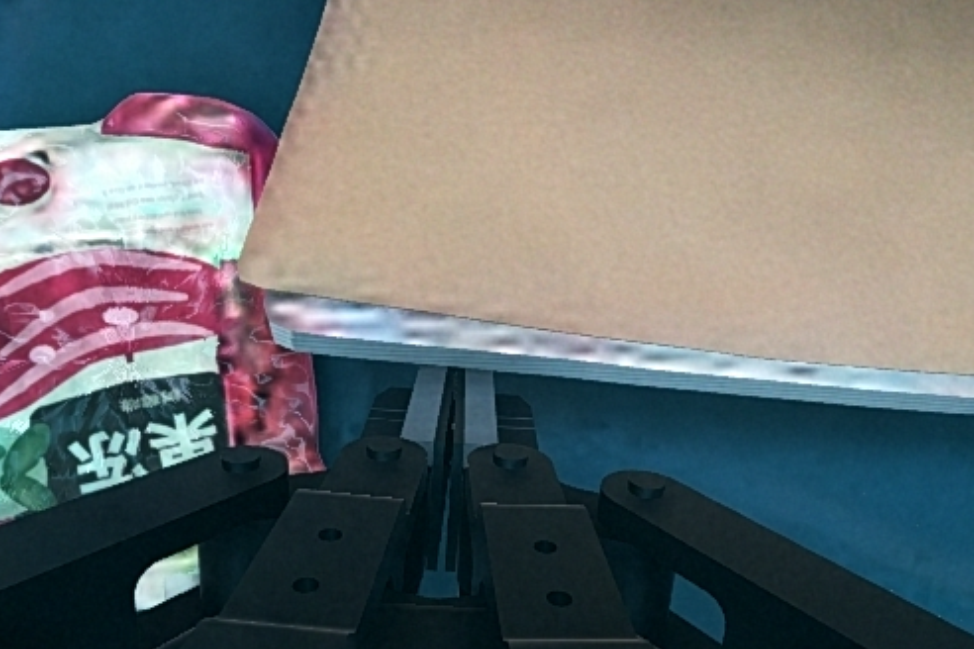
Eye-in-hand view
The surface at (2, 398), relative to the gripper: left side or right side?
Relative to the gripper, the surface at (2, 398) is on the left.
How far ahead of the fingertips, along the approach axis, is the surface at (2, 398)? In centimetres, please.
The forward distance from the fingertips along the gripper's axis to the surface at (2, 398) is 3 cm.
